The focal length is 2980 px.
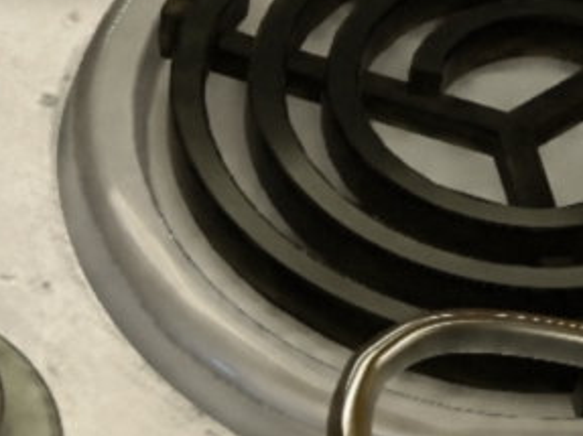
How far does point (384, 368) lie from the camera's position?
0.308m

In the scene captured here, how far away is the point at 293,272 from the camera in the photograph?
1.370 feet

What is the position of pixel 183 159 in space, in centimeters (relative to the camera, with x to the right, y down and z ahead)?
(-1.6, -0.9, 43.2)

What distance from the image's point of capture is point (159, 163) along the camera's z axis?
0.446 metres

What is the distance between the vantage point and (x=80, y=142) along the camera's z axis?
0.441 metres

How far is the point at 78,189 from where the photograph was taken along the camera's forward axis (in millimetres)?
437

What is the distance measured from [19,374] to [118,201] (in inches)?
1.26

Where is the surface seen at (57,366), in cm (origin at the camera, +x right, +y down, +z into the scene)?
(-3.3, 2.1, 42.2)

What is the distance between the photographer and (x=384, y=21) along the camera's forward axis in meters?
0.457

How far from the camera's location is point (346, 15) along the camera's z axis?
47.2 centimetres

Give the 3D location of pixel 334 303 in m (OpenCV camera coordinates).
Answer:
(0.006, 0.012, 0.415)

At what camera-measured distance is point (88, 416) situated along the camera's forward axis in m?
0.416

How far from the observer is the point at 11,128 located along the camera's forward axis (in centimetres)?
45.5
